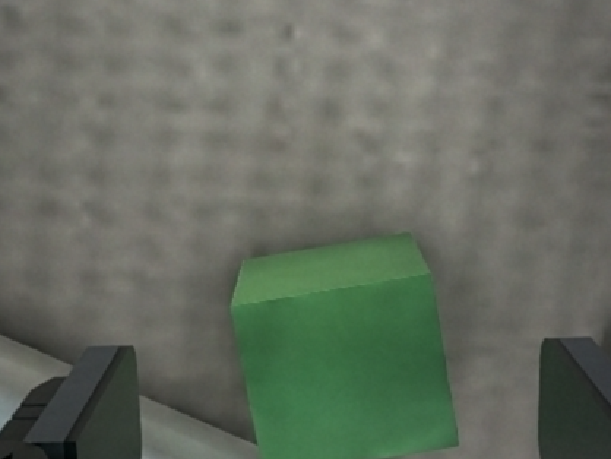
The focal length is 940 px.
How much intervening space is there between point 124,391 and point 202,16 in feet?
0.269

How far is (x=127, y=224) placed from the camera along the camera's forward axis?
0.199m

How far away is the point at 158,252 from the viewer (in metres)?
0.200

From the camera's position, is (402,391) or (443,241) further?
(443,241)

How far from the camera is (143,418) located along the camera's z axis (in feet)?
0.631

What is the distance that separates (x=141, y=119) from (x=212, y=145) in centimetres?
1.6

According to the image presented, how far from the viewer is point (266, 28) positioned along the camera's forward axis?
0.621 ft

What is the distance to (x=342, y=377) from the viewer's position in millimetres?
171

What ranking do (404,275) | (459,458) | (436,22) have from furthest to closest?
(459,458)
(436,22)
(404,275)

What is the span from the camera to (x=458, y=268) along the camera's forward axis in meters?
0.201

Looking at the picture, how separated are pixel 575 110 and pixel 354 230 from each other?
2.03 inches

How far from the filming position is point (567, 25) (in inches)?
7.46

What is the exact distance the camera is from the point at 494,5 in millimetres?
188

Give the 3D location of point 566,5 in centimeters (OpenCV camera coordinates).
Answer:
(5.2, -4.5, 18.8)

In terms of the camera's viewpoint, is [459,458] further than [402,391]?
Yes

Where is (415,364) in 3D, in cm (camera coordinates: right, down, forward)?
(2.0, 2.4, 17.0)
